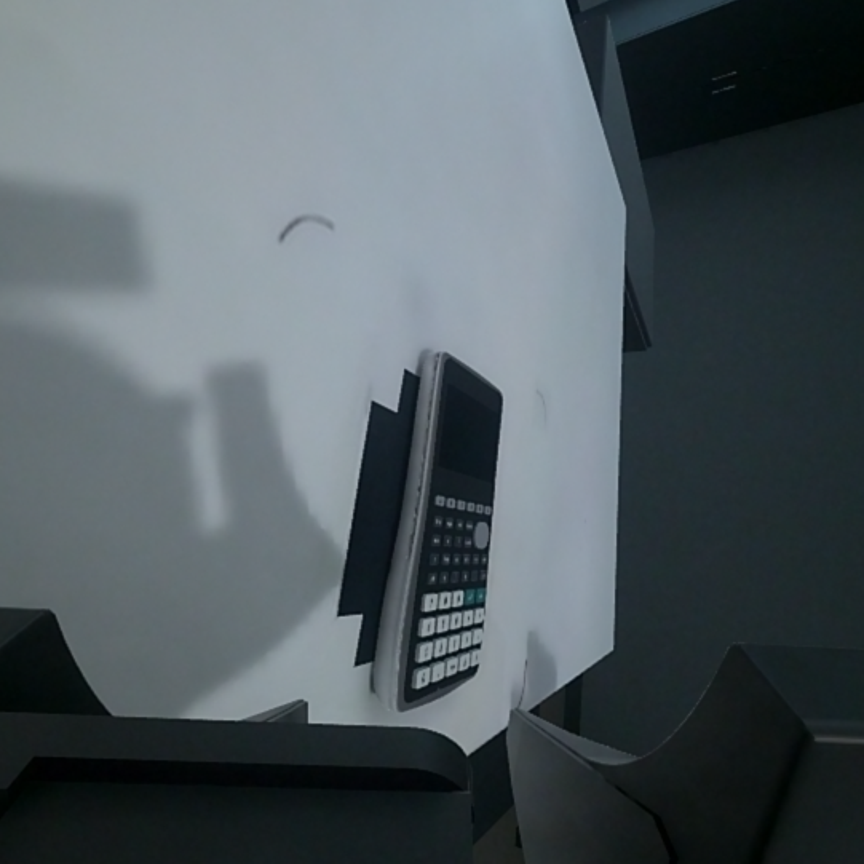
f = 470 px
on the wrist cam picture how far up or down is pixel 11,400 from where the fingers aim
A rough figure will do.
Answer:
Roughly 9 cm up.
Determine the left-right offset of pixel 56,187 from the fingertips. A rough figure will do.
Answer:
About 9 cm to the left, I think.
Is the fingertip distance to the calculator at 454,500 shorter than 30 cm? Reply YES or NO.
Answer:
YES.
Where's pixel 246,331 relative to the claw, left or right?
Answer:
That's left.
Looking at this photo, what's the depth of pixel 11,400? A rough figure will do.
Answer:
Pixel 11,400 sits about 12 cm away.
How far is it, along the gripper's heading, from the fingertips to pixel 246,331? A rough figure will do.
Answer:
7 cm ahead.
